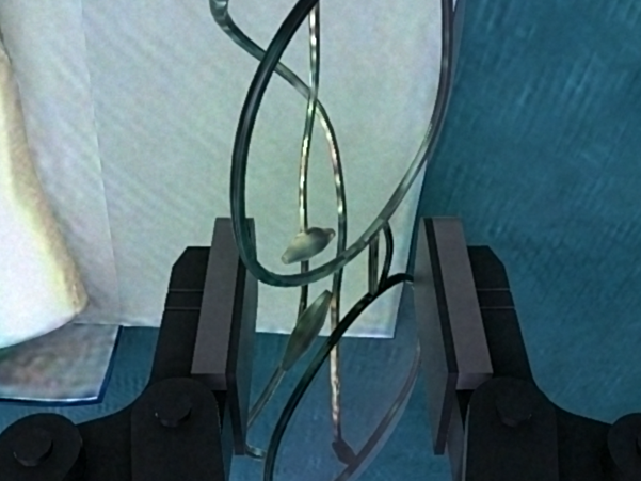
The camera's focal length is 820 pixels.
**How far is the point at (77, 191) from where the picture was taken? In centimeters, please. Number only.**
22.8

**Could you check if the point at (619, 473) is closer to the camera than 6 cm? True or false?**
False.

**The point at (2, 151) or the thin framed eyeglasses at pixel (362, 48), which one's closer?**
thin framed eyeglasses at pixel (362, 48)

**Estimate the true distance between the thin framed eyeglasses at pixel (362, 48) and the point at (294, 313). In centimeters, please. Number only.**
16.2

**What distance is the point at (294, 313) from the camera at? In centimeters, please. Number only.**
26.1

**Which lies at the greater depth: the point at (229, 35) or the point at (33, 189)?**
point at (33, 189)

